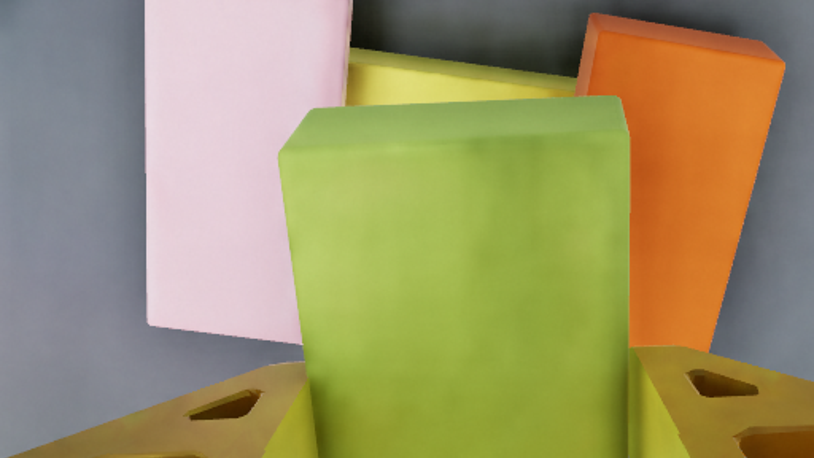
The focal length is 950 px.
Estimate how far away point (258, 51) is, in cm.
14.4
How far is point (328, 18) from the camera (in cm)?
14.2
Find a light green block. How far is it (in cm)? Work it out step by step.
Location: (409, 374)
Edge pixels: (294, 287), (629, 287)
Apparent span = 629 - 294 = 335 px
Real span ≈ 3.1 cm
Distance = focal length * real span / apparent span = 950 * 3.1 / 335 = 8.8 cm
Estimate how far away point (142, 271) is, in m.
0.185
